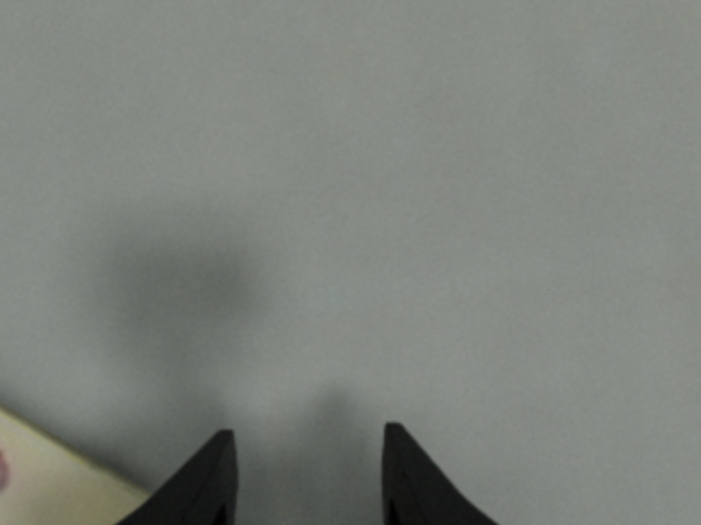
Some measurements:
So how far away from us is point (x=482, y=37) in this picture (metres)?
0.177 m
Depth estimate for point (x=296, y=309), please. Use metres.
0.162 m
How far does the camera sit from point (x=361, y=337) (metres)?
0.161 m
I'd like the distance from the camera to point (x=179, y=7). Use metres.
0.176 m
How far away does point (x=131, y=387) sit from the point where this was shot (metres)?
0.157 m
